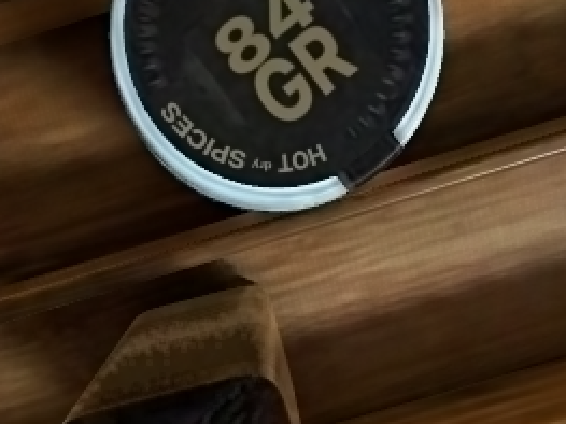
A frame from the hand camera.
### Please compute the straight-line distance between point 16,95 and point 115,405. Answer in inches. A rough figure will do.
Roughly 4 in

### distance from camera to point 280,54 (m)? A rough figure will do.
Roughly 0.13 m

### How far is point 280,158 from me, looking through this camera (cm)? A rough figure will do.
Roughly 13 cm

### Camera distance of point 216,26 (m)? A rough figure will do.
Roughly 0.12 m

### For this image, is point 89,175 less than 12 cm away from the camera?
No

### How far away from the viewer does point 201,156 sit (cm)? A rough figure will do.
Roughly 13 cm

